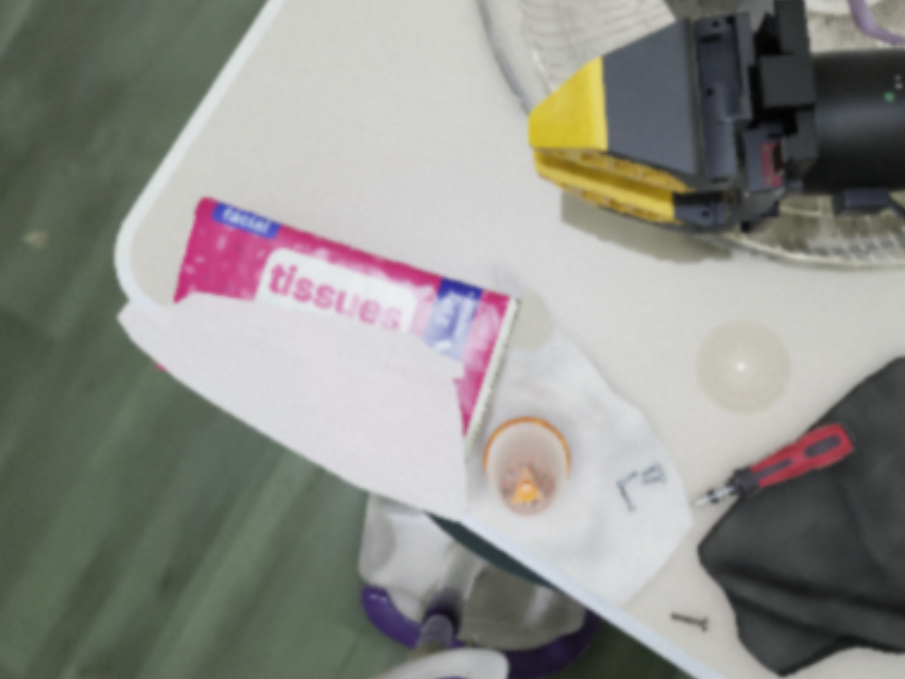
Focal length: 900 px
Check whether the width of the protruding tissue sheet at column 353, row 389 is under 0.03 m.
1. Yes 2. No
2
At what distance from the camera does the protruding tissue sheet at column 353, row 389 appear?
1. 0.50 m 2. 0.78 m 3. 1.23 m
1
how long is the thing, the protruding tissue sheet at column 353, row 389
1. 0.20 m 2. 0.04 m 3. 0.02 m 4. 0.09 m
1
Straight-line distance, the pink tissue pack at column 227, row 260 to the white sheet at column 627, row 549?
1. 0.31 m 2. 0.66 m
1
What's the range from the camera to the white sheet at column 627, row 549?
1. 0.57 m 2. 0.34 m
1
